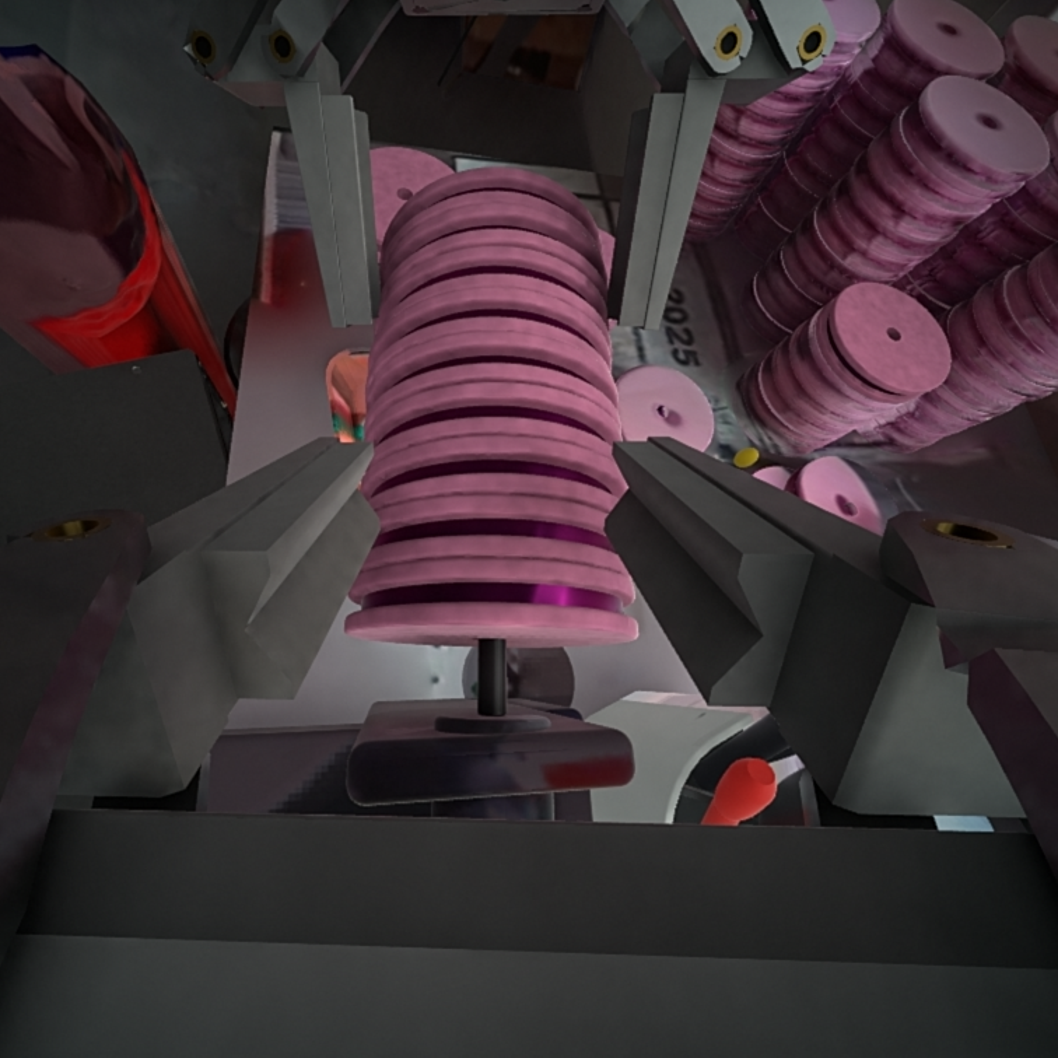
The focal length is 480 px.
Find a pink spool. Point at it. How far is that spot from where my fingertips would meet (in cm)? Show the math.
Where the fingertips would meet: at (491, 482), depth ≈ 11.0 cm
Pink spool: at (894, 329), depth ≈ 32.2 cm
Forward = object depth - fingertip depth = 32.2 - 11.0 = 21.2 cm
Right of the fingertips ≈ 28.4 cm
Down from the fingertips ≈ -12.1 cm
Total distance = sqrt(forward^2 + right^2 + down^2) = sqrt(21.2^2 + 28.4^2 + (-12.1)^2) = 37.4 cm
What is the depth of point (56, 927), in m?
0.019
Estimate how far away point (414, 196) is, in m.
0.159
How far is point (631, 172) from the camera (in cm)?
14.2
